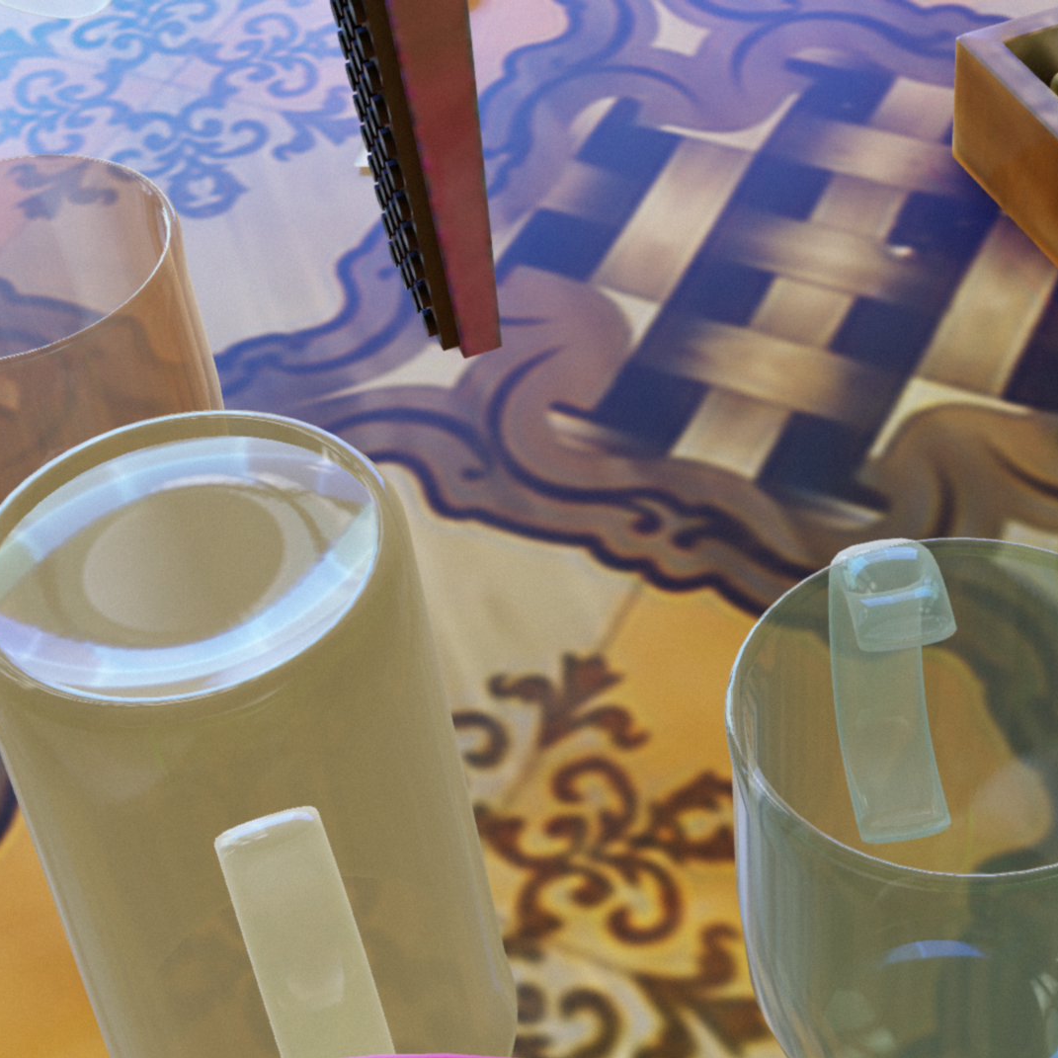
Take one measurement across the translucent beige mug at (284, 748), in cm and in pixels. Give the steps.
Real size ≈ 7.0 cm
Opposite edges: (20, 809), (450, 710)
Size in pixels = √((450 − 20)² + (809 − 710)²) = 441 px
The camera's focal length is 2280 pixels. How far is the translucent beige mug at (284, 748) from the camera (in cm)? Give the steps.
Depth = focal length × real size ÷ size in pixels = 2280 × 7.0 ÷ 441 = 36.2 cm
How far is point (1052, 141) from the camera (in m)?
0.566
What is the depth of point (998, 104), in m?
0.588
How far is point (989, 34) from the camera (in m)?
0.598
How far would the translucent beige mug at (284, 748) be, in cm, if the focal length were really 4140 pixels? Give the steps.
Depth = focal length × real size ÷ size in pixels = 4140 × 7.0 ÷ 441 = 65.7 cm
